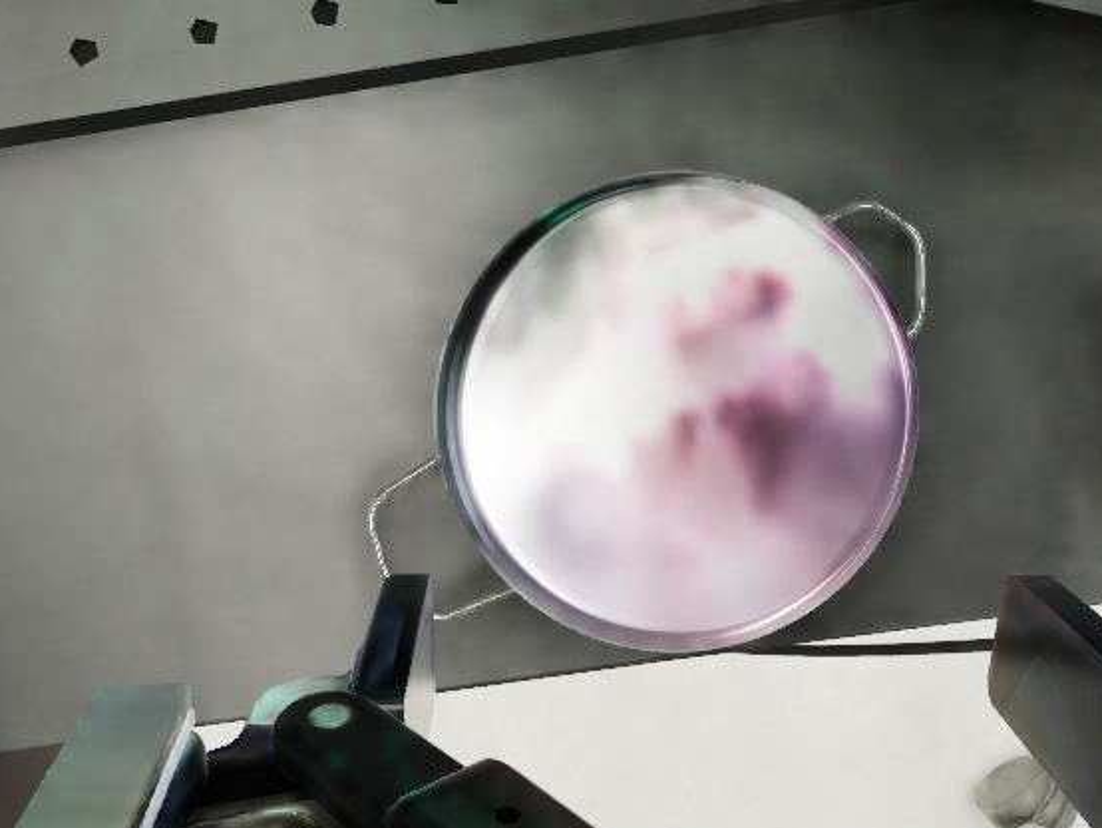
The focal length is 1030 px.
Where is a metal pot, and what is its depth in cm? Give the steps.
Position in the image: (731, 472)
Edge pixels: (435, 378), (916, 443)
Size in the image = sqrt((916 - 435)**2 + (443 - 378)**2) = 485 px
True size ~ 8.4 cm
Distance = focal length * true size / size in the image = 1030 * 8.4 / 485 = 17.8 cm
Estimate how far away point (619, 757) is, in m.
0.938
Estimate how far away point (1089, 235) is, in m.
0.227
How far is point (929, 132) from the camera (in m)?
0.226
